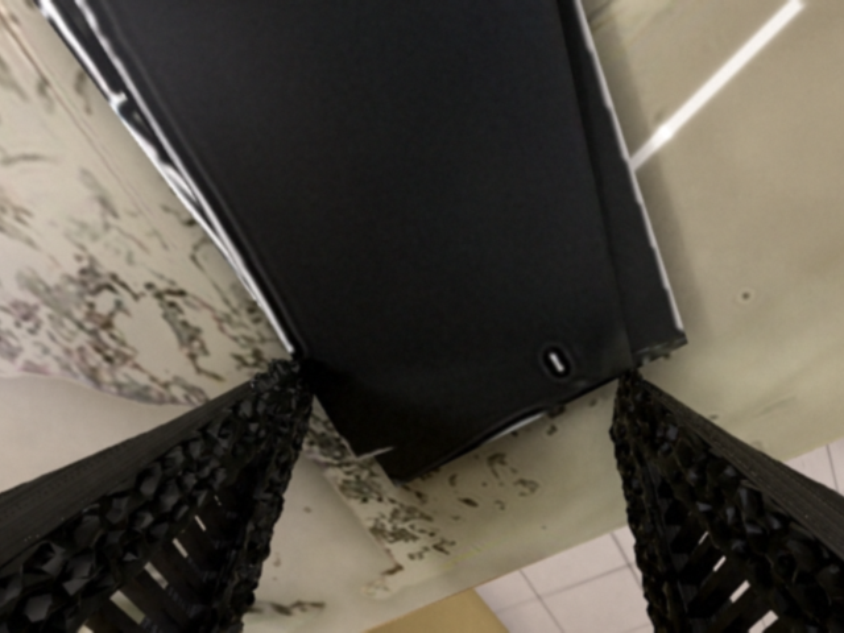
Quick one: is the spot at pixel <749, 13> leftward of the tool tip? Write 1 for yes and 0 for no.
0
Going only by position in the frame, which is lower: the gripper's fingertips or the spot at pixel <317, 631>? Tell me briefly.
In the frame, the spot at pixel <317, 631> appears lower than the gripper's fingertips.
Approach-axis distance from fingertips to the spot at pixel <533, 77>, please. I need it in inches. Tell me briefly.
Roughly 0.4 in.
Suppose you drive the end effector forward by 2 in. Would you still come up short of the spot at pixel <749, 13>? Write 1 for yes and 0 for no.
0
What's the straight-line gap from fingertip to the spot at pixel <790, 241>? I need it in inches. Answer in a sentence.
Distance is 3.5 in.
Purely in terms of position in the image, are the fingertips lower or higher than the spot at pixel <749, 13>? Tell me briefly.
In the image, the fingertips appear lower than the spot at pixel <749, 13>.
